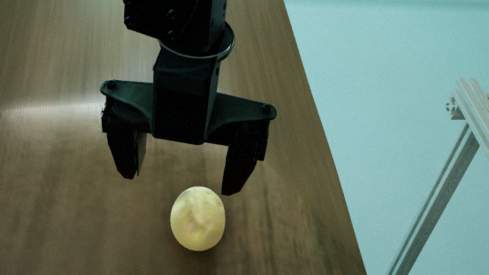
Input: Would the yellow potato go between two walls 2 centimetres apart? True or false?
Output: False
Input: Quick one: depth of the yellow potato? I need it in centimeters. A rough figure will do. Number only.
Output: 41
